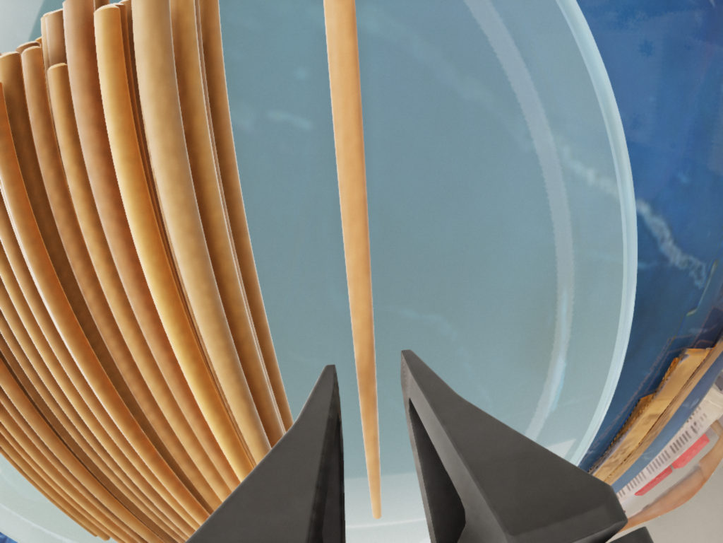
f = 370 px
What's the distance to the chopstick at column 349, row 180 from the camera position, in cm?
8.6 centimetres
what's the gap in depth from point column 593, row 488 to point column 349, row 200
Report lengths in cm.
4.8 centimetres
Relative to the camera, is point column 222, row 416 nearer than point column 211, row 96? Write 1 for yes and 0 for no.
0
Estimate the camera's range to point column 207, row 188. Report lengths in cm.
6.9 centimetres
How far would I have to move to get from point column 659, row 509 to the chopstick at column 349, row 180 in a straight line, in cm?
123.6 centimetres
Distance of point column 659, row 509 from the lens, in cm?
66.0 centimetres
